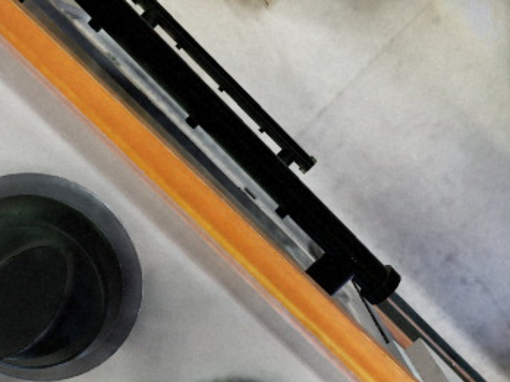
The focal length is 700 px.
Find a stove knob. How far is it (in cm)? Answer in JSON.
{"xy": [2, 261], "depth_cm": 17.3}
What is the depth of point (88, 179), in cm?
18.8
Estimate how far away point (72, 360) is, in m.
0.194
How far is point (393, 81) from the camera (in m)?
0.738
